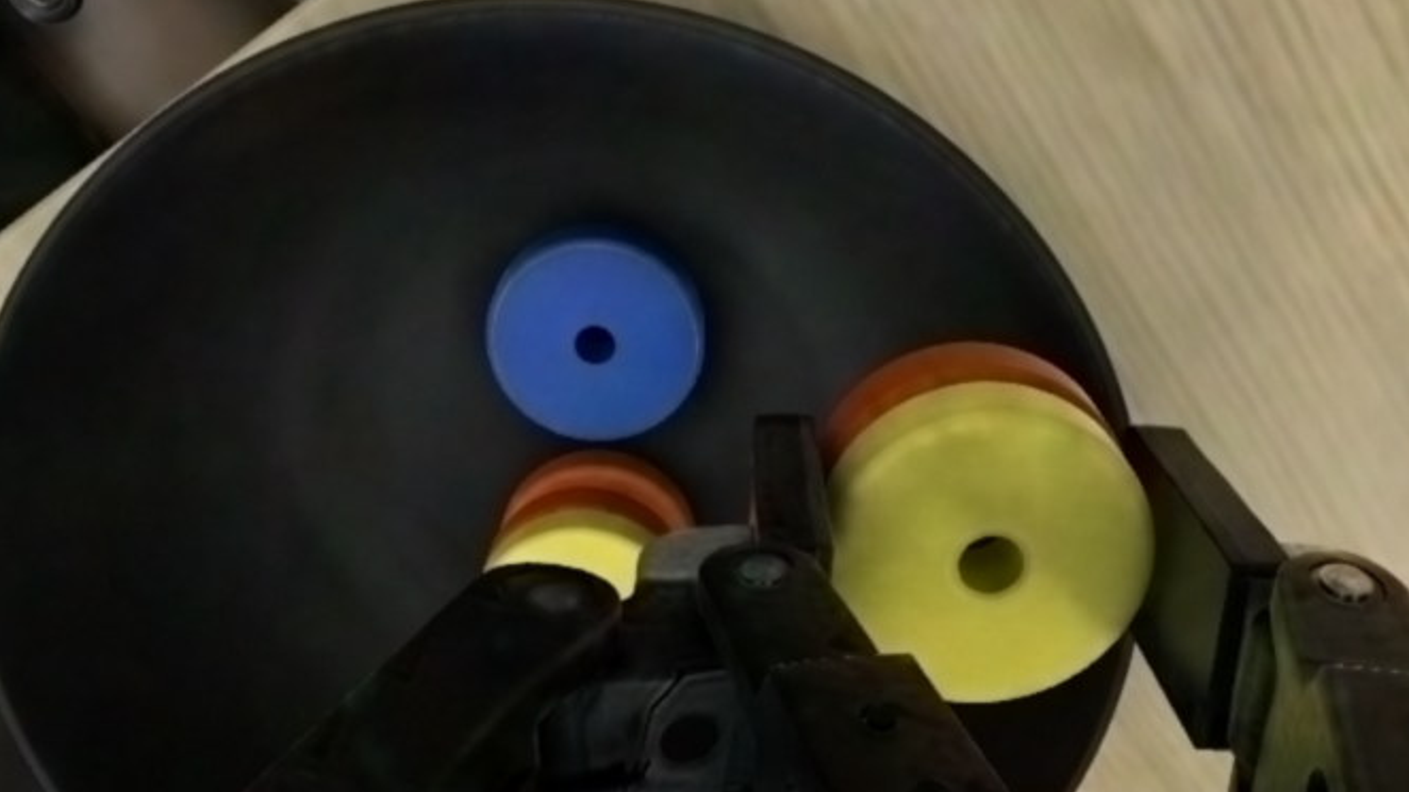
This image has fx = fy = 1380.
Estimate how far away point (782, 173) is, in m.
0.23
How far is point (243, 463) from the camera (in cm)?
25.0
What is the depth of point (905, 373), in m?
0.16
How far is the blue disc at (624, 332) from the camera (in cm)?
24.1
